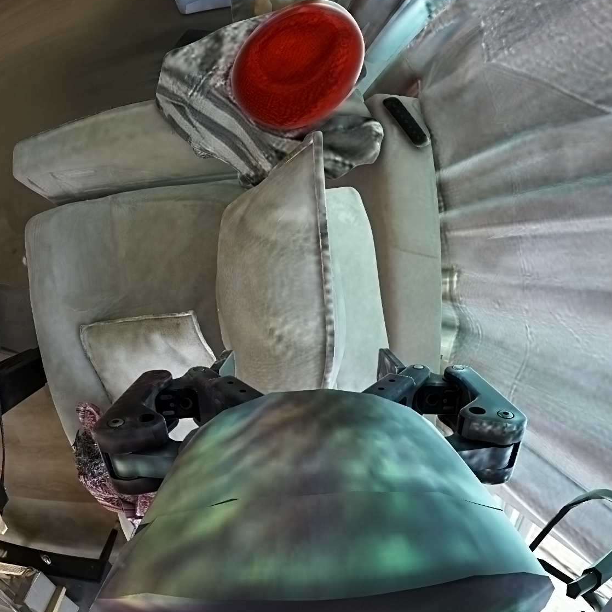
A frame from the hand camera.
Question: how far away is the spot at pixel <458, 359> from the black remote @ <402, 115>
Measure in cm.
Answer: Approximately 47.3 cm

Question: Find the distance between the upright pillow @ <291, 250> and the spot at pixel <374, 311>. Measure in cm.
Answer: Approximately 25.5 cm

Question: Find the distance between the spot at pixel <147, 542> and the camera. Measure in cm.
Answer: Approximately 2.6 cm

